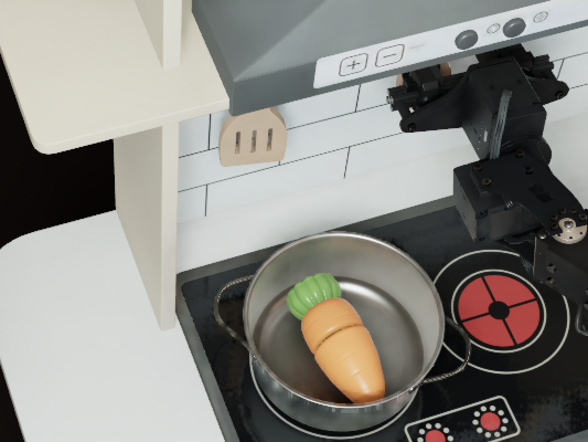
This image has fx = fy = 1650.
Q: Let me know whether the surface at (170, 177) is farther from the camera than 50 cm. Answer yes or no.
A: yes
Q: please estimate depth for the surface at (168, 329)
(Unit: centimeters)
A: ~103.4 cm
Q: What's the camera's distance to the wooden spatula @ (238, 158), in centimeters?
A: ~99.4 cm
Q: I'm trying to tell which is farther from the camera, the surface at (174, 58) or the surface at (93, 245).
A: the surface at (93, 245)
Q: Kindly provide the distance between the surface at (278, 174) and the surface at (253, 176). (Unit: centimeters)
A: ~1.9 cm
Q: Please tell me the depth of the surface at (278, 174) as seen from the camera. (Unit: centimeters)
A: ~107.2 cm
Q: distance the wooden spatula @ (238, 158) and the surface at (93, 245)
(Unit: centimeters)
A: ~13.0 cm
Q: Please tell me the depth of the surface at (98, 298) as seen from the camera. (Unit: centimeters)
A: ~104.3 cm
